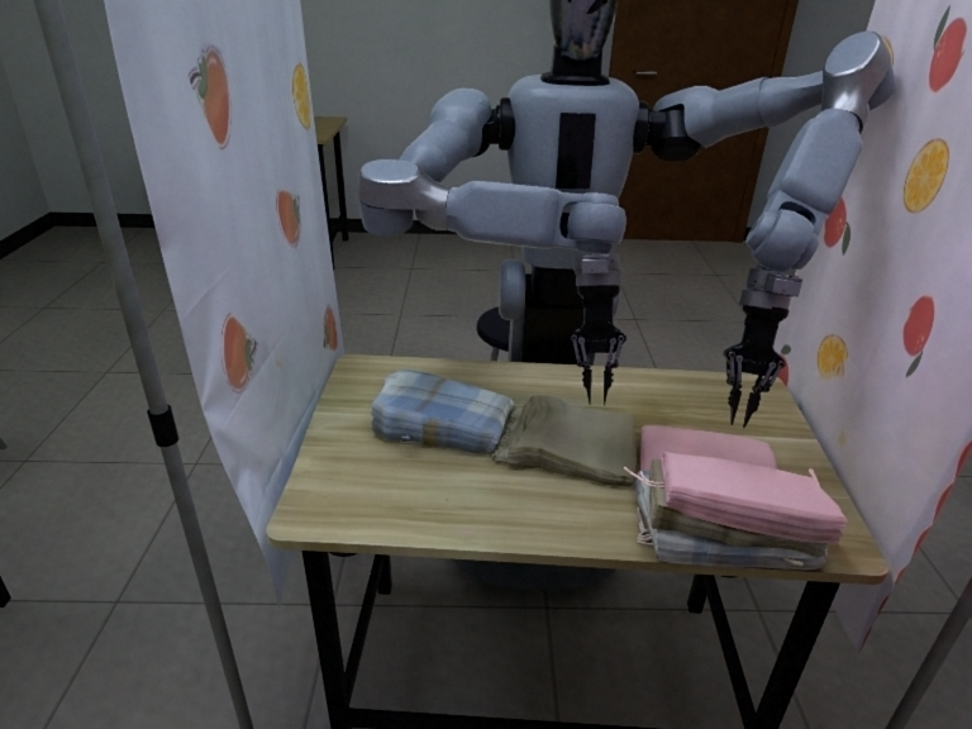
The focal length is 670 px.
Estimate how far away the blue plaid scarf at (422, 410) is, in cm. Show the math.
Physical size ≈ 25.6 cm
Edges: (375, 397), (502, 432)
Size in pixels = sqrt((502 - 375)^2 + (432 - 397)^2) = 132 px
Depth = focal length * physical size / size in pixels = 670 * 25.6 / 132 = 129.9 cm
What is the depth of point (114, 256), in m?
0.753
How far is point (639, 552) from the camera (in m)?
1.082
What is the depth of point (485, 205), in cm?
109.4
